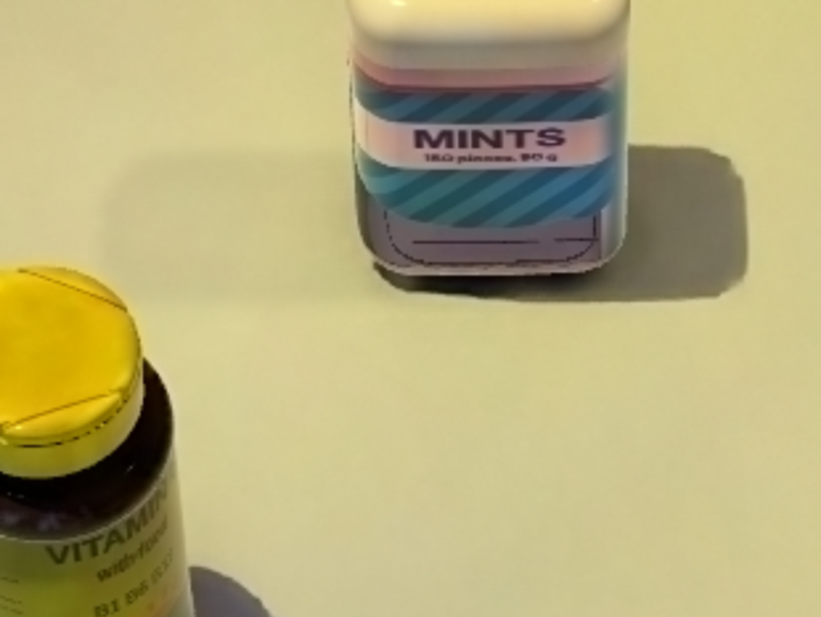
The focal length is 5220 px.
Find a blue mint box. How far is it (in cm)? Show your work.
Location: (483, 117)
Endpoints: (349, 94), (627, 94)
Apparent size = 627 - 349 = 278 px
Physical size ≈ 5.8 cm
Depth = focal length * physical size / apparent size = 5220 * 5.8 / 278 = 108.9 cm
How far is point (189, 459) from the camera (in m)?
1.117
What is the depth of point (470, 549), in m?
1.107
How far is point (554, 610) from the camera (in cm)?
110.0
